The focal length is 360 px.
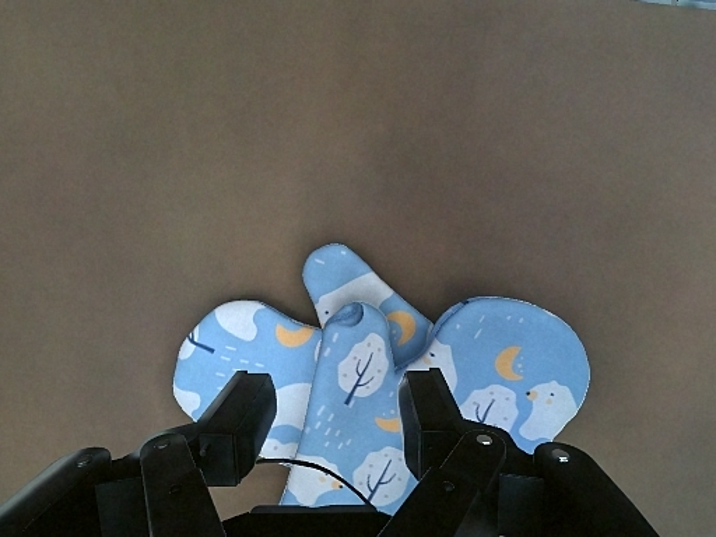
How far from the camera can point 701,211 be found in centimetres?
26.3

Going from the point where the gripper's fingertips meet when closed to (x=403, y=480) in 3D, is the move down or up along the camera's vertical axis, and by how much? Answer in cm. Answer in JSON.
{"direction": "down", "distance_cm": 9.4}

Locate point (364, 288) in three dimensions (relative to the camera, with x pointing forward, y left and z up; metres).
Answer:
(0.259, -0.004, -0.014)

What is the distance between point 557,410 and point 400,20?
0.29 meters

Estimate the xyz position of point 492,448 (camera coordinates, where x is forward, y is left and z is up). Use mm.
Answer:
(100, -37, -50)

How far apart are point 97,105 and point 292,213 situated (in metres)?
0.16

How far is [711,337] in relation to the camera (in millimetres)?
276

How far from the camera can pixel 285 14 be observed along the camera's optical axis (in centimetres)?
24.8

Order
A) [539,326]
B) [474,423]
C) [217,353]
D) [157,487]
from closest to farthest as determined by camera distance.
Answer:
[157,487], [474,423], [539,326], [217,353]

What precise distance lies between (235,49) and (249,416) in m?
0.24

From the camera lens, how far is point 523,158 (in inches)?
10.21

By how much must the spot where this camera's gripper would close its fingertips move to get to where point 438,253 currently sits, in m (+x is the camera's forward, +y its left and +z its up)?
(0.098, -0.069, 0.065)

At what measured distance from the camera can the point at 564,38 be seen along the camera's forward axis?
24.7cm

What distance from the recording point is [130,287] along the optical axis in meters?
0.28

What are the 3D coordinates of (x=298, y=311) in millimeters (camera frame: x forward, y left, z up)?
(278, 46, -33)

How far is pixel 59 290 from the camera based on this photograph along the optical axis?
27.9cm

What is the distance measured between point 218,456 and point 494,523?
85 mm

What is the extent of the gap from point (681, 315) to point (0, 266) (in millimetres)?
518

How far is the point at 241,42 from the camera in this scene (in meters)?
0.25

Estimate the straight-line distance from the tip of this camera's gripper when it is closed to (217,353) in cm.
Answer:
12.9

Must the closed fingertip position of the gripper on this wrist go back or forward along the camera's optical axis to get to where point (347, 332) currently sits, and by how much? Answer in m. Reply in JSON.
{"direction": "forward", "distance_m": 0.063}

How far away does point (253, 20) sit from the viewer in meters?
0.25

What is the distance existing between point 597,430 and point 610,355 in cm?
6.2

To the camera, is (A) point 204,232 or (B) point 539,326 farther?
(A) point 204,232

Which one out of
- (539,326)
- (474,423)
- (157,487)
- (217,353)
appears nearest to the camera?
(157,487)

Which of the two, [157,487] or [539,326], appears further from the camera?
[539,326]

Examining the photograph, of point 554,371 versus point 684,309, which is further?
point 684,309
